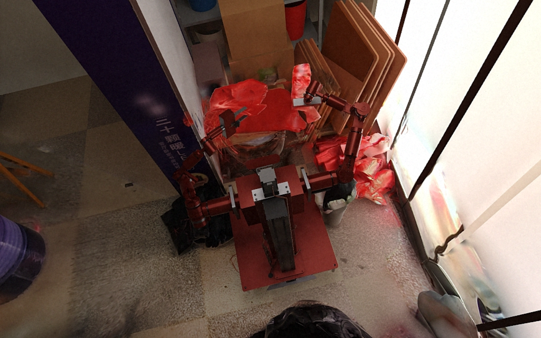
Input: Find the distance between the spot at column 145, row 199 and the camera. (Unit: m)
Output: 2.52
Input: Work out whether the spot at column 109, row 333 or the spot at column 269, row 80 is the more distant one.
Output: spot at column 269, row 80
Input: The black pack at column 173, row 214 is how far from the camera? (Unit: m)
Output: 2.36
